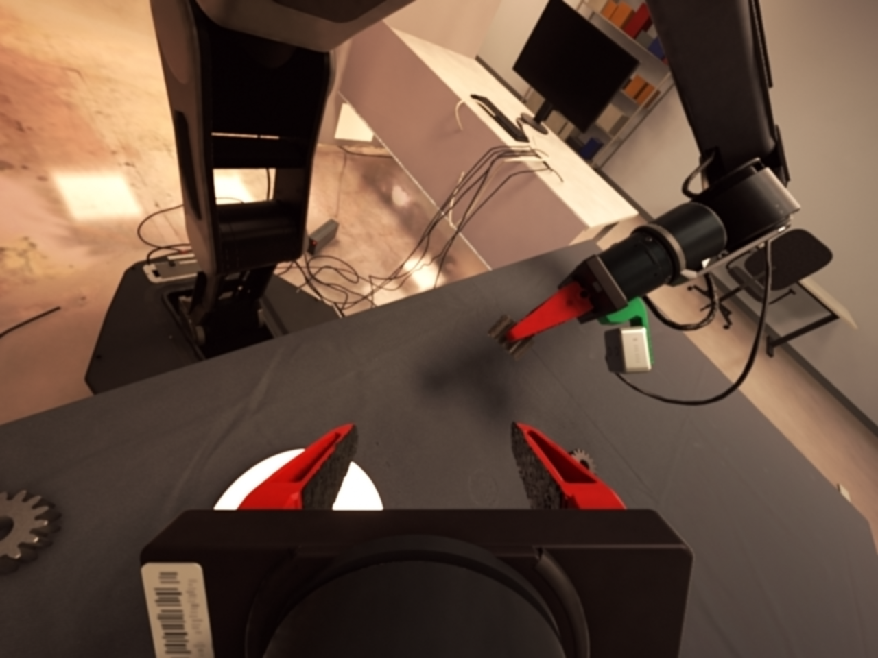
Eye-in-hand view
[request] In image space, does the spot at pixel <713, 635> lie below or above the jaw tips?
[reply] below
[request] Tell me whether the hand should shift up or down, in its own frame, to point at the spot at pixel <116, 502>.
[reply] down
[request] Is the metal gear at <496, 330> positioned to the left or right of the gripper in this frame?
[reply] right
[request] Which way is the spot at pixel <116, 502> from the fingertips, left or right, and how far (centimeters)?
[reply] 22.5 to the left
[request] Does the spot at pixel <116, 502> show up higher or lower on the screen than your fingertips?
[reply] lower
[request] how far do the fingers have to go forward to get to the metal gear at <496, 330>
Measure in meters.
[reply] 0.170
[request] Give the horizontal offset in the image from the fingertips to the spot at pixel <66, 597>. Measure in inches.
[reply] 8.8 to the left
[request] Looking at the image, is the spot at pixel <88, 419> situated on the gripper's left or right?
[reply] left
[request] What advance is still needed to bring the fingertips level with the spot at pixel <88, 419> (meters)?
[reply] 0.091
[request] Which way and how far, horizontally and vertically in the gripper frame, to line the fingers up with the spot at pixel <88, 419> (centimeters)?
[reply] 26.3 to the left / 3.9 down
